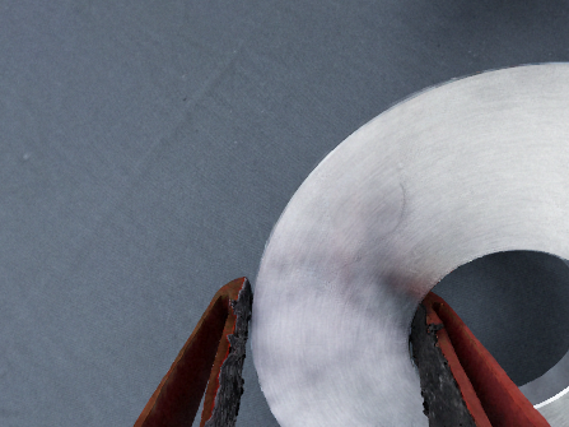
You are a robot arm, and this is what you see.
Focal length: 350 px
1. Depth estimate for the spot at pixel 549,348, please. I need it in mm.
176 mm.
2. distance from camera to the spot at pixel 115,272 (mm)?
220 mm.
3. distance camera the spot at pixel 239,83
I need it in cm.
24.4 cm.
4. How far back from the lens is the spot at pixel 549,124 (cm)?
7.5 cm.
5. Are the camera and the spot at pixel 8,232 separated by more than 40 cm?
No.
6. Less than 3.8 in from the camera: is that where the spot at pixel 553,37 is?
No.
